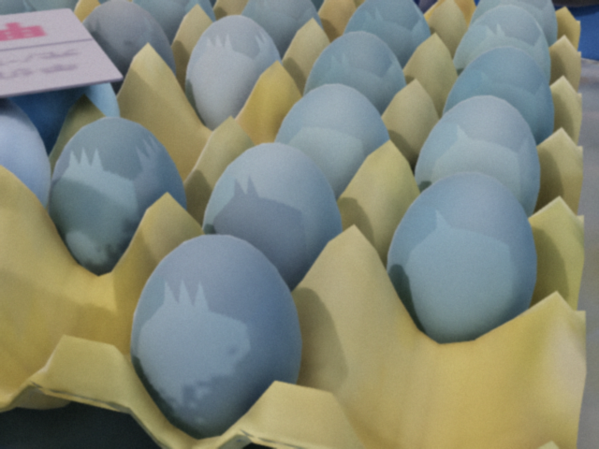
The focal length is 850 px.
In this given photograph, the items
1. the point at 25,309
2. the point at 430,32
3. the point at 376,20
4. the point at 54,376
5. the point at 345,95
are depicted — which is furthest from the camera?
the point at 430,32

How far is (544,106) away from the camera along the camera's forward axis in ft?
0.98

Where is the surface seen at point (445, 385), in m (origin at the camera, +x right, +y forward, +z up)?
(0.037, 0.216, -0.041)

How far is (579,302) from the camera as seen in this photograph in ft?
0.93

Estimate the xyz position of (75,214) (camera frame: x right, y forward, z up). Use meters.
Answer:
(-0.062, 0.236, 0.003)

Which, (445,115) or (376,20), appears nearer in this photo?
(445,115)

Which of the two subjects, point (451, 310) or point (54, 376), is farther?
point (451, 310)

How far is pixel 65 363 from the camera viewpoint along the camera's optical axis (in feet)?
0.62

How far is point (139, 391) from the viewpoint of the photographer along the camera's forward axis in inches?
7.48

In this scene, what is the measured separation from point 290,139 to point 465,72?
80 mm

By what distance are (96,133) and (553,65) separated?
214mm

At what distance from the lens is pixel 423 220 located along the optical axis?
0.719 ft

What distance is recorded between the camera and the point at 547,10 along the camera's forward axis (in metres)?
0.38

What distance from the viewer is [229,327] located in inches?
7.19

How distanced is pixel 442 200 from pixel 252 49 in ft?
0.41

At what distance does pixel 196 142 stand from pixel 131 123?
0.254ft

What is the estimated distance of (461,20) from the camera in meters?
0.37
